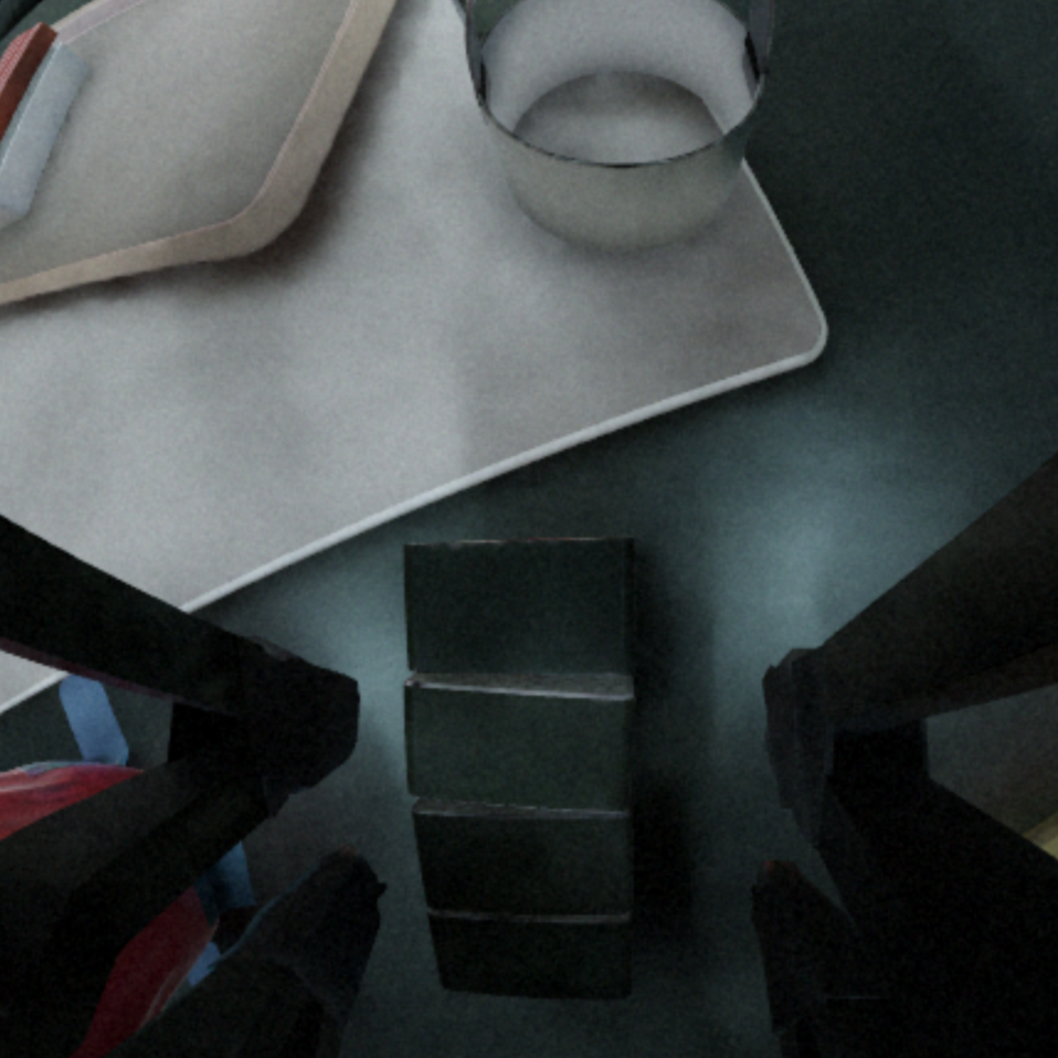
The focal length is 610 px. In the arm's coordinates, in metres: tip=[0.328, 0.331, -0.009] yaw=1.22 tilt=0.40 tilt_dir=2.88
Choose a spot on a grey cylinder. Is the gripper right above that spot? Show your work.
Grey cylinder: pixel (630, 20)
Where the gripper would land: (579, 796)
Offset right in the picture ≈ 0.013 m
Offset up in the picture ≈ 0.173 m
Picture right, in the arm's axes = (cos(yaw), sin(yaw)) = (cos(1.22), sin(1.22)) = (0.344, 0.939)
Picture up, in the arm's axes = (-sin(yaw), cos(yaw)) = (-0.939, 0.344)
Move = offset right × picture right + offset up × picture up = 0.013 × (0.344, 0.939) + 0.173 × (-0.939, 0.344) = (-0.158, 0.072) m
New position = tip + move = (0.328, 0.331) + (-0.158, 0.072) = (0.170, 0.403) m
Length of the move = √((-0.158)² + 0.072²) = 0.174 m
Lined up (within 0.02 m)? 0.174 ≥ 0.02, so no
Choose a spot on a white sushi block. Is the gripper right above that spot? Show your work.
White sushi block: pixel (11, 208)
Where the gripper would land: (579, 796)
Offset right in the picture ≈ -0.196 m
Offset up in the picture ≈ 0.177 m
Picture right, in the arm's axes = (cos(yaw), sin(yaw)) = (cos(1.22), sin(1.22)) = (0.344, 0.939)
Picture up, in the arm's axes = (-sin(yaw), cos(yaw)) = (-0.939, 0.344)
Move = offset right × picture right + offset up × picture up = -0.196 × (0.344, 0.939) + 0.177 × (-0.939, 0.344) = (-0.234, -0.123) m
New position = tip + move = (0.328, 0.331) + (-0.234, -0.123) = (0.094, 0.208) m
Length of the move = √((-0.234)² + (-0.123)²) = 0.264 m
Lined up (within 0.02 m)? 0.264 ≥ 0.02, so no
